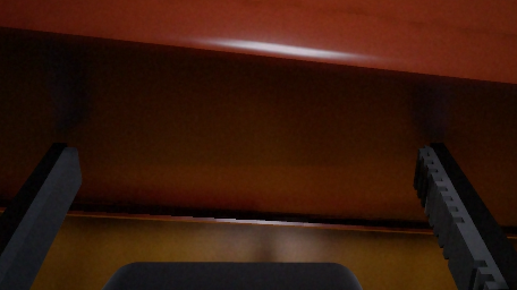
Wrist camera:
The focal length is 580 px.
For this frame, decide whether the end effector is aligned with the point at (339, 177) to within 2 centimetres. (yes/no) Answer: No
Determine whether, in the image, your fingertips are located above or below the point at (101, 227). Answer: Above
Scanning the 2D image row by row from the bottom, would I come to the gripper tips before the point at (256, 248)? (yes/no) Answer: No
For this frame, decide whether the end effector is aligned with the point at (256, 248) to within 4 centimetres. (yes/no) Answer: No
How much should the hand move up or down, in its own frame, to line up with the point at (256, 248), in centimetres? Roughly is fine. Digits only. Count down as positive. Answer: 7
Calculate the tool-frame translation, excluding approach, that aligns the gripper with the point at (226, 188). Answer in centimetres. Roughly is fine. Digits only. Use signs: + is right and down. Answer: [-1, 3]
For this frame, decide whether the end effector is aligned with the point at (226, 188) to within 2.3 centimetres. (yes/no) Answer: No
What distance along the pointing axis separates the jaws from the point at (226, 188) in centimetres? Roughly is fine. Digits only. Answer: 4
